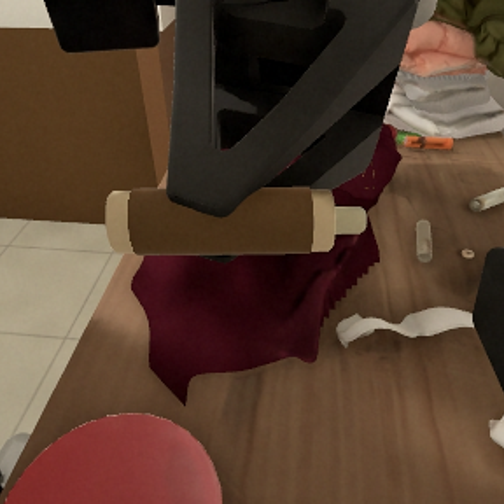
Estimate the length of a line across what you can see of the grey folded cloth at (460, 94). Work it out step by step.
True size ≈ 11.8 cm
Opposite edges: (406, 94), (491, 94)
Size in the image = 491 − 406 = 85 px
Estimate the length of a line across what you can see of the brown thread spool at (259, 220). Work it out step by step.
True size ≈ 5.9 cm
Opposite edges: (105, 223), (365, 219)
Size in the image = √((365 − 105)² + (223 − 219)²) = 260 px
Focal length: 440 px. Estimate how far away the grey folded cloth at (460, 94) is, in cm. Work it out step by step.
Distance from the camera = focal length × true size ÷ size in the image = 440 × 11.8 ÷ 85 = 61.1 cm
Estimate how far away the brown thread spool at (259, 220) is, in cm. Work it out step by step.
Distance from the camera = focal length × true size ÷ size in the image = 440 × 5.9 ÷ 260 = 10.0 cm
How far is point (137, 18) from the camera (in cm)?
17.8
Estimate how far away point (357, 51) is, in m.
0.108
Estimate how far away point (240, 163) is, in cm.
9.9
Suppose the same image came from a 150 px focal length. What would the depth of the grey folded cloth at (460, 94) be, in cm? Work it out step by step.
Distance from the camera = focal length × true size ÷ size in the image = 150 × 11.8 ÷ 85 = 20.8 cm
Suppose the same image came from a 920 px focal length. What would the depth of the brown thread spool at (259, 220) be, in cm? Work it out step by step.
Distance from the camera = focal length × true size ÷ size in the image = 920 × 5.9 ÷ 260 = 20.9 cm
